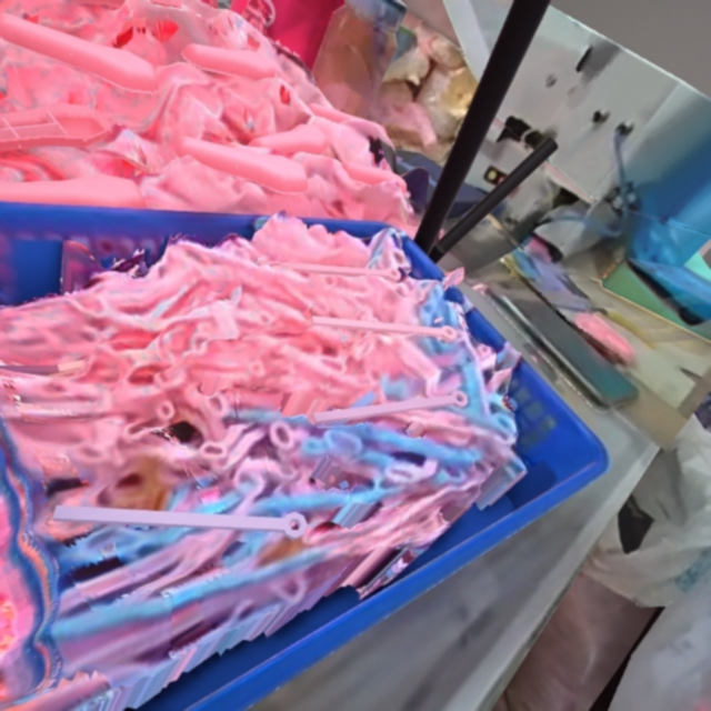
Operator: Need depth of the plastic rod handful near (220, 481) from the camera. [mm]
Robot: 209 millimetres.
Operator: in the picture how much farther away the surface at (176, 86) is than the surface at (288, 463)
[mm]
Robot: 89 millimetres.
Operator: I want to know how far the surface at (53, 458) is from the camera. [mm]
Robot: 179 millimetres.
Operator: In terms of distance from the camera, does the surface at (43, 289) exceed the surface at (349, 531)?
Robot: Yes.
